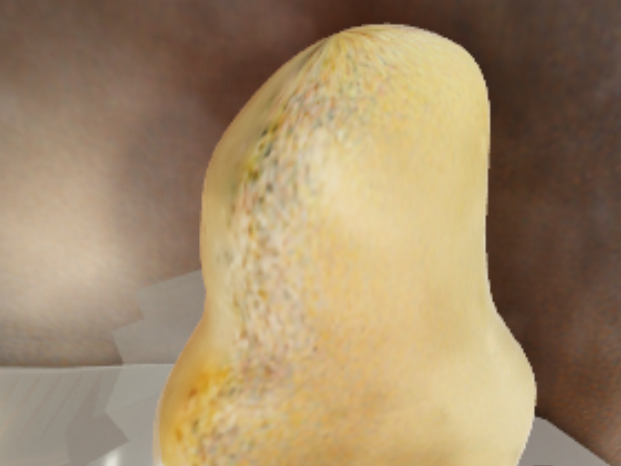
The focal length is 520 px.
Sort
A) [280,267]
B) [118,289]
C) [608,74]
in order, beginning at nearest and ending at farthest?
[280,267] → [608,74] → [118,289]

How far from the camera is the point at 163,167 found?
0.11m

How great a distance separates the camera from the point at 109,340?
13.2 cm

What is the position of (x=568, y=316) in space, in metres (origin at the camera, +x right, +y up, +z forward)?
(0.062, -0.020, 0.116)

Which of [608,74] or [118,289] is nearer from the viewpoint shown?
[608,74]

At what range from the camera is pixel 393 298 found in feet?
0.23

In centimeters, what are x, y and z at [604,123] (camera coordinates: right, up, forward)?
(5.5, 2.0, 9.7)

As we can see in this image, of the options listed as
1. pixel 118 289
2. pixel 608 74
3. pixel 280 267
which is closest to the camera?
pixel 280 267

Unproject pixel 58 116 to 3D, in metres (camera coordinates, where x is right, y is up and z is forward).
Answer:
(-0.045, 0.020, 0.108)

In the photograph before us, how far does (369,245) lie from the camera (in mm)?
68

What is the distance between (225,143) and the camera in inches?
3.03

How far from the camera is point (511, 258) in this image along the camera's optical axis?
111 millimetres

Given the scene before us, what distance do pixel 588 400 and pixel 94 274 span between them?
0.420ft

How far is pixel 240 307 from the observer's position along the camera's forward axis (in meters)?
0.07

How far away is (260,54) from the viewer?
9.9 cm

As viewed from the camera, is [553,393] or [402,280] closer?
[402,280]

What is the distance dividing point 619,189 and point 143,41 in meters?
0.09

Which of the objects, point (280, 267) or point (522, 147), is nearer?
point (280, 267)

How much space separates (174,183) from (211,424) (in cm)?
5.3

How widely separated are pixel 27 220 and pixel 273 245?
0.07 metres

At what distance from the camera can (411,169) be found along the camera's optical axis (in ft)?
0.22

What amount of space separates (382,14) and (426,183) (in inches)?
1.51

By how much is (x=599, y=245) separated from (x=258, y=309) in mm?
78
